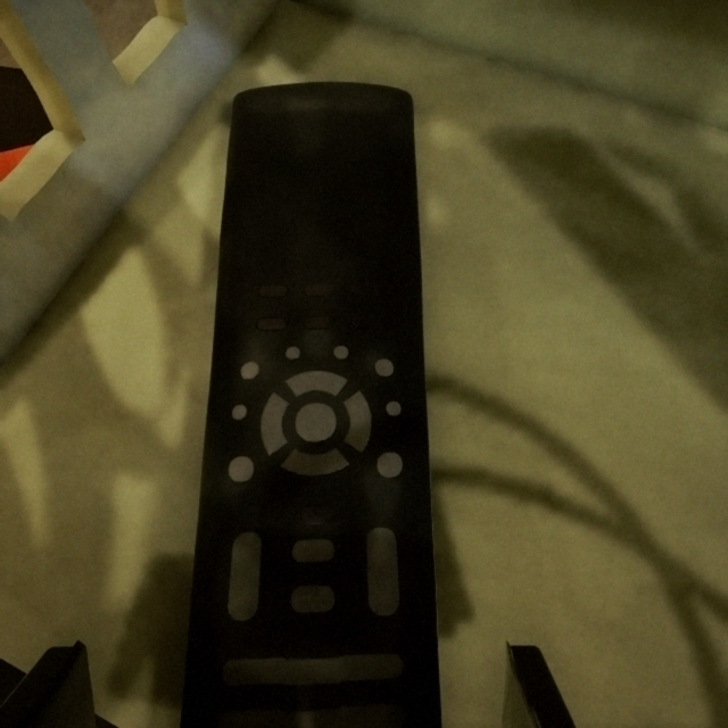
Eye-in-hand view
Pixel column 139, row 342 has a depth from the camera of 17.1 centimeters.
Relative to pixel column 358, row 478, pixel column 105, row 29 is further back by 83.5 centimeters.
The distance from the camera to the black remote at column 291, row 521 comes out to 12.2 centimeters.
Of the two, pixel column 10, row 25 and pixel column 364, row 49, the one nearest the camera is pixel column 10, row 25.
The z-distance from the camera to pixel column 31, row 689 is 9.7 centimeters.
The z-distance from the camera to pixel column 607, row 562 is 14.5 centimeters.
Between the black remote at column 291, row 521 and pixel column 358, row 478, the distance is 1.8 centimeters.
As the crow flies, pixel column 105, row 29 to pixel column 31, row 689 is 115.4 centimeters.
